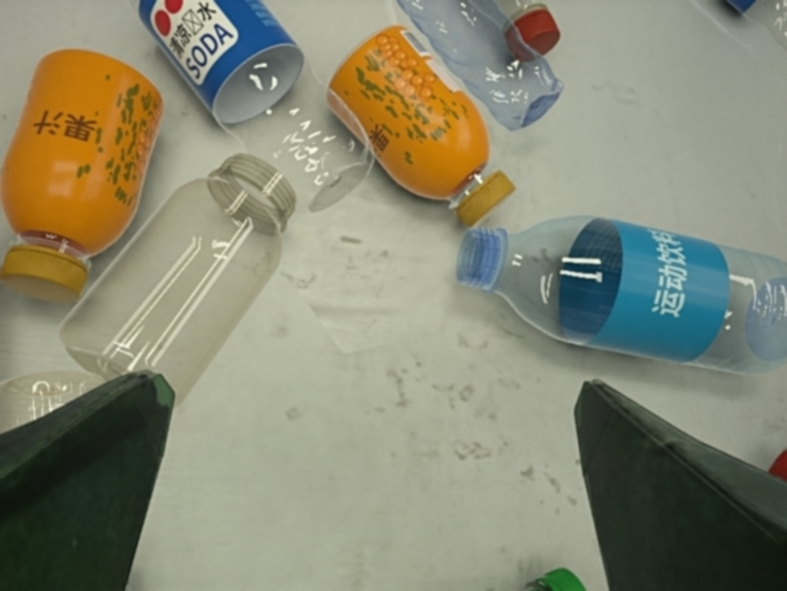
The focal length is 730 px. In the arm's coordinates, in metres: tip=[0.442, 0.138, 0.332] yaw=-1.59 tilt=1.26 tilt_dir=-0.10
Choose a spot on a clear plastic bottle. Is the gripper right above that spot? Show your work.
Clear plastic bottle: pixel (649, 296)
Spot straight below the gripper: (252, 497)
Gap right in the picture ≈ 0.194 m
Gap up in the picture ≈ 0.106 m
Picture right, in the arm's axes = (cos(yaw), sin(yaw)) = (cos(-1.59), sin(-1.59)) = (-0.019, -1.000)
Picture up, in the arm's axes = (-sin(yaw), cos(yaw)) = (1.000, -0.019)
Move = gap right · picture right + gap up · picture up = 0.194 · (-0.019, -1.000) + 0.106 · (1.000, -0.019) = (0.102, -0.196) m
Target = tip + move = (0.442, 0.138) + (0.102, -0.196) = (0.544, -0.058) m
Distance to move = √(0.102² + (-0.196)²) = 0.221 m
Lined up (within 0.02 m)? 0.221 ≥ 0.02, so no
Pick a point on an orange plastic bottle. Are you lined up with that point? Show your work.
Orange plastic bottle: pixel (82, 195)
Spot straight below the gripper: (252, 497)
Gap right in the picture ≈ -0.094 m
Gap up in the picture ≈ 0.126 m
Picture right, in the arm's axes = (cos(yaw), sin(yaw)) = (cos(-1.59), sin(-1.59)) = (-0.019, -1.000)
Picture up, in the arm's axes = (-sin(yaw), cos(yaw)) = (1.000, -0.019)
Move = gap right · picture right + gap up · picture up = -0.094 · (-0.019, -1.000) + 0.126 · (1.000, -0.019) = (0.128, 0.092) m
Target = tip + move = (0.442, 0.138) + (0.128, 0.092) = (0.570, 0.230) m
Distance to move = √(0.128² + 0.092²) = 0.158 m
Lined up (within 0.02 m)? 0.158 ≥ 0.02, so no
